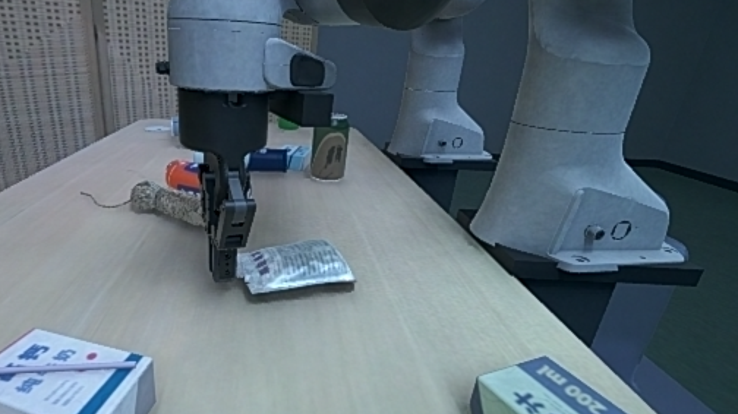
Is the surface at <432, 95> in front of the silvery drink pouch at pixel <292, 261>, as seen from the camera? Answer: No
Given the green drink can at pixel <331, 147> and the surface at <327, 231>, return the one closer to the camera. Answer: The surface at <327, 231>
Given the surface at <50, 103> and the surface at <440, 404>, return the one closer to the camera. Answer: The surface at <440, 404>
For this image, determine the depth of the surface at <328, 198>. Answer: 729 millimetres
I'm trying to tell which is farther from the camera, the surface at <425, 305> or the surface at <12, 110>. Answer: The surface at <12, 110>
